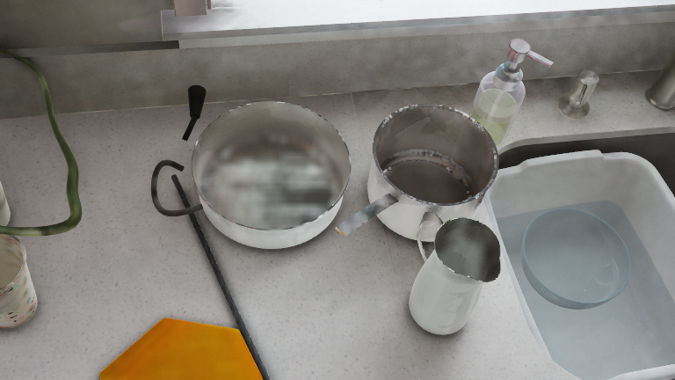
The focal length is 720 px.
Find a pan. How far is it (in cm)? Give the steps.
Location: (244, 175)
Edge pixels: (194, 146), (341, 200)
Size in pixels = sqrt((341 - 194)^2 + (200 - 146)^2) = 157 px
Physical size ≈ 21.9 cm
Depth = focal length * physical size / size in pixels = 720 * 21.9 / 157 = 100.4 cm
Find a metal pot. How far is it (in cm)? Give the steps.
Location: (412, 158)
Edge pixels: (401, 235), (455, 108)
Size in pixels = sqrt((455 - 401)^2 + (235 - 108)^2) = 138 px
Physical size ≈ 19.3 cm
Depth = focal length * physical size / size in pixels = 720 * 19.3 / 138 = 100.7 cm
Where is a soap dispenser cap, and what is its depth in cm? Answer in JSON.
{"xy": [505, 71], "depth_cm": 100.2}
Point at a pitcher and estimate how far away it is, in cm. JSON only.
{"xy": [445, 292], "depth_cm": 85.3}
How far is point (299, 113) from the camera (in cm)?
105.5
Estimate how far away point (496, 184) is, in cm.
114.0
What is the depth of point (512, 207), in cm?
120.5
